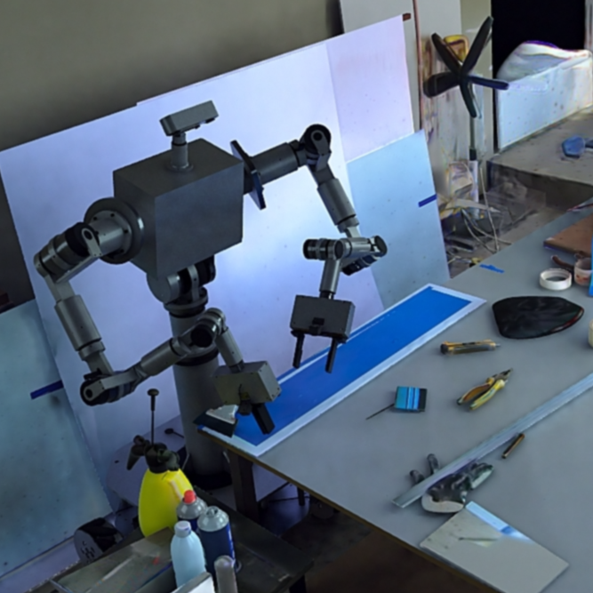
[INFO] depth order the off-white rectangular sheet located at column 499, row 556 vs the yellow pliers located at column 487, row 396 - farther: The yellow pliers.
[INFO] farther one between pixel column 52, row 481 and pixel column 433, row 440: Pixel column 52, row 481.
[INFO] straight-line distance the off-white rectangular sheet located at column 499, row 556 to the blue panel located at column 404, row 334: 0.90 m.
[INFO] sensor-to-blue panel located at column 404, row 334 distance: 2.96 m.
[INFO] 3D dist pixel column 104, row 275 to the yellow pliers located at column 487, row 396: 1.36 m.
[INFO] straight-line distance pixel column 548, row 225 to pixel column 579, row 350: 0.78 m.
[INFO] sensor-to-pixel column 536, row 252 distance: 3.33 m.
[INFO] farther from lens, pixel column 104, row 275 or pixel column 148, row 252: Pixel column 104, row 275.
